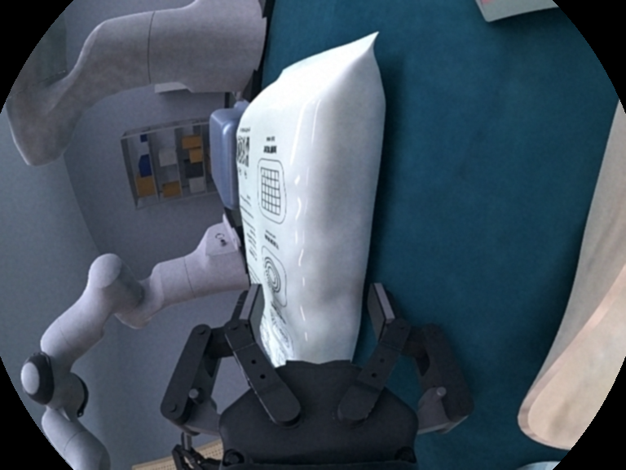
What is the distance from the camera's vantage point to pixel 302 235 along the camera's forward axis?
118 millimetres

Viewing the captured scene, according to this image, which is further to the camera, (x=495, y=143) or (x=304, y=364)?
(x=304, y=364)

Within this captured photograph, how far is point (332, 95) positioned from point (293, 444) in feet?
0.463

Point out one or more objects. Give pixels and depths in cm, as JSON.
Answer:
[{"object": "long white package", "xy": [331, 169], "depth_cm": 10.4}]

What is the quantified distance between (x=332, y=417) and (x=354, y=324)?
0.097m

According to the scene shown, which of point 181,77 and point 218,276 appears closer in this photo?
point 181,77

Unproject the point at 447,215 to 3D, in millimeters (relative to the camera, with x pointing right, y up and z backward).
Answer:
(67, 10, -103)

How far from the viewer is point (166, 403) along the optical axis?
66mm

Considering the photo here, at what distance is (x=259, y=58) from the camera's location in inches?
8.78

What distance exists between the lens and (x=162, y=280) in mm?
442

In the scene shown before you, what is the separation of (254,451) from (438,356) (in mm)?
93

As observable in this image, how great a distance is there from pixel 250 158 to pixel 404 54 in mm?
116

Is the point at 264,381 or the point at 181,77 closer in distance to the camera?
the point at 264,381

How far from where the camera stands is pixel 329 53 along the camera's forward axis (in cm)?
11.0

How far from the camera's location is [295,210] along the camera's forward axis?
11.4 centimetres

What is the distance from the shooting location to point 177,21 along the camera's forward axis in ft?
0.494

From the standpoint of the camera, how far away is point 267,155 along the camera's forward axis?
0.122 m

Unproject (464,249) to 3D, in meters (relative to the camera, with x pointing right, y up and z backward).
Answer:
(0.075, -0.007, -0.097)
